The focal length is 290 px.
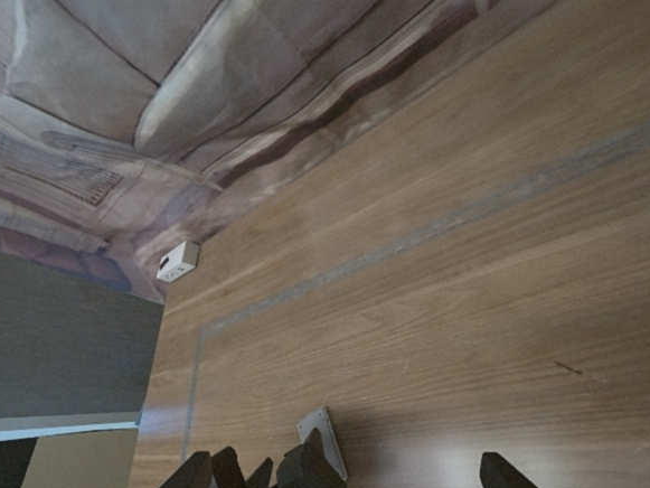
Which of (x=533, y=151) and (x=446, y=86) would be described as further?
(x=446, y=86)

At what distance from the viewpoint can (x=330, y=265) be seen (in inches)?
19.70

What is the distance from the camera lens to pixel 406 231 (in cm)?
43.0

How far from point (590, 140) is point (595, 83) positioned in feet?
0.264

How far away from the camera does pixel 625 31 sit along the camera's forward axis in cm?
34.2

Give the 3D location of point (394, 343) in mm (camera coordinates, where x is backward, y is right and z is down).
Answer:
(-377, 93, 133)

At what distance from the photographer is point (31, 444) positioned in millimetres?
1287

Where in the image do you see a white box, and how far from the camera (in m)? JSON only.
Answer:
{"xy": [180, 264], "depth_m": 0.798}

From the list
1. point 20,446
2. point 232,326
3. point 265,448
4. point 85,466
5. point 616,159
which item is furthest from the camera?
point 85,466

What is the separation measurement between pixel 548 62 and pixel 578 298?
32.4 cm

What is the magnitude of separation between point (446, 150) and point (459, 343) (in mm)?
283

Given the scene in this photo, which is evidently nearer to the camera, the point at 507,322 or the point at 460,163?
the point at 507,322

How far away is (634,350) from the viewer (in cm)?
24.1

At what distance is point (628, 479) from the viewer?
0.217 m

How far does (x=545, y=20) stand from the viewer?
41.5 cm

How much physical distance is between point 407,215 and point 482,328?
19.1 centimetres

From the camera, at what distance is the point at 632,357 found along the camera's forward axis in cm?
24.0

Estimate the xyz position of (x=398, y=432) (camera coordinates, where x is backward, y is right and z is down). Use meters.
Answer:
(-0.333, 0.088, 0.225)
